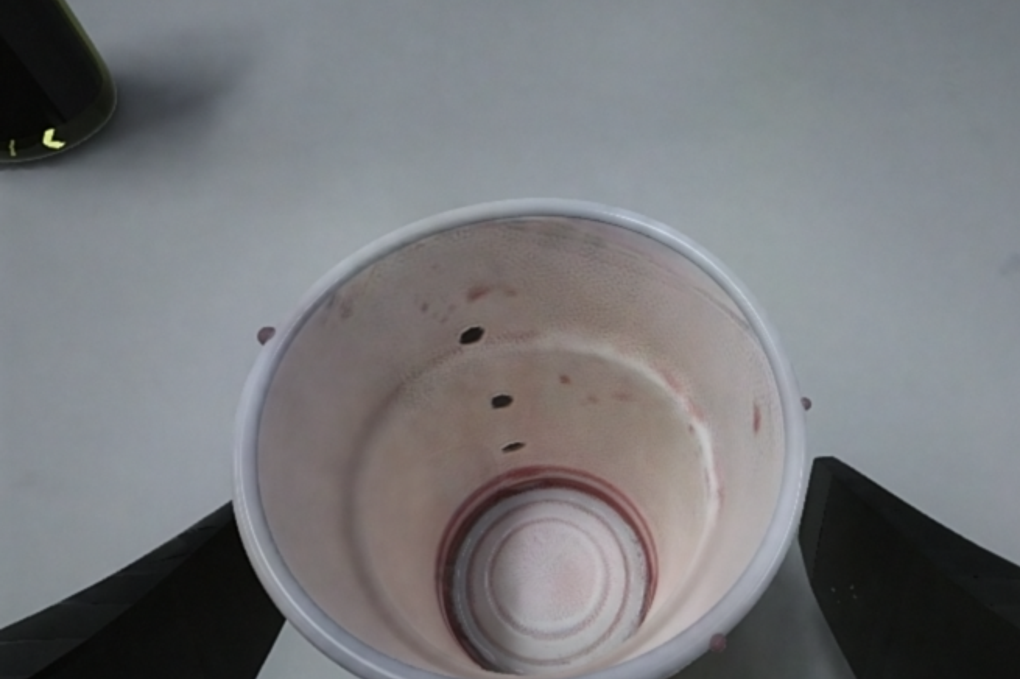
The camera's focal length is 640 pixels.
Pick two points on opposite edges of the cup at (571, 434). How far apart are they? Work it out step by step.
Physical span ~ 7.0 cm
Edge pixels: (258, 578), (781, 339)
Span in the image = sqrt((781 - 258)**2 + (578 - 339)**2) = 575 px
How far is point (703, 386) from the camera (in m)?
0.11
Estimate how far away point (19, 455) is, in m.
0.17
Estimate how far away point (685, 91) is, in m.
0.27
